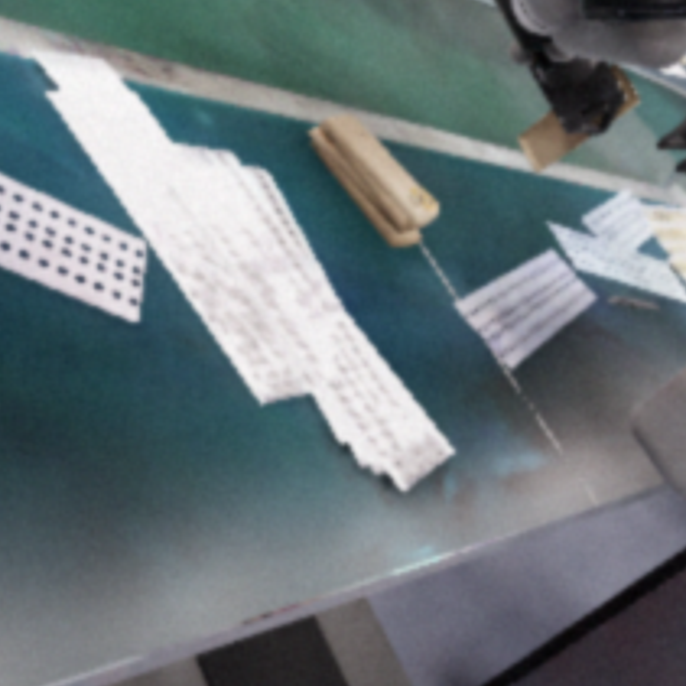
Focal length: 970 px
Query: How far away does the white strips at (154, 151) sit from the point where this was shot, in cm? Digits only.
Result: 74.1
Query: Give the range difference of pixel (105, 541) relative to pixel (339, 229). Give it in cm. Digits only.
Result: -35.0
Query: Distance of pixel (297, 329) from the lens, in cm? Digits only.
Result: 69.8
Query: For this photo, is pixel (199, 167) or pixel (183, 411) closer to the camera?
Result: pixel (183, 411)
